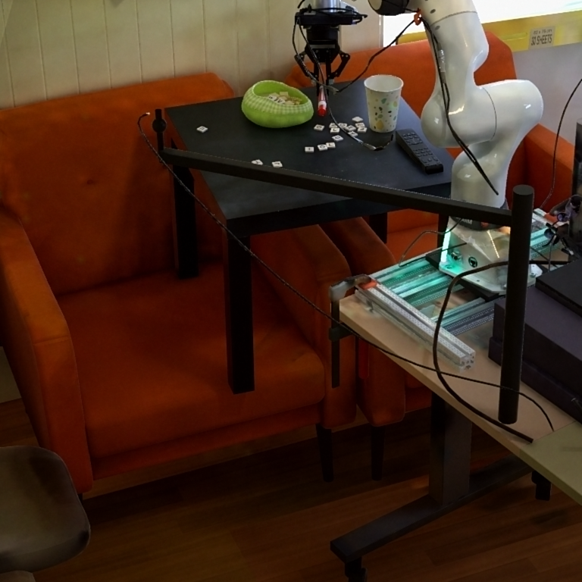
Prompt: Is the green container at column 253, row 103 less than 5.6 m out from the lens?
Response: Yes.

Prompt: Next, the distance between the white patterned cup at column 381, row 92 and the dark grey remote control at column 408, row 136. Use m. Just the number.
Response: 0.12

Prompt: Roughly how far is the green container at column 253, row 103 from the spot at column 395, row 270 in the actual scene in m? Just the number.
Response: 0.59

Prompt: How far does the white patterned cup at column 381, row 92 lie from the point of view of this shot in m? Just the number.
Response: 3.51

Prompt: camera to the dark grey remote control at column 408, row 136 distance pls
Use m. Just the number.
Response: 3.51

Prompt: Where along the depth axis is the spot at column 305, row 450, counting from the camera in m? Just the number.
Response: 4.04

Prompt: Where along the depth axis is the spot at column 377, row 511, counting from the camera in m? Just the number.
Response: 3.84

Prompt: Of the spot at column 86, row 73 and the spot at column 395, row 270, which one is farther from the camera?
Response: spot at column 86, row 73

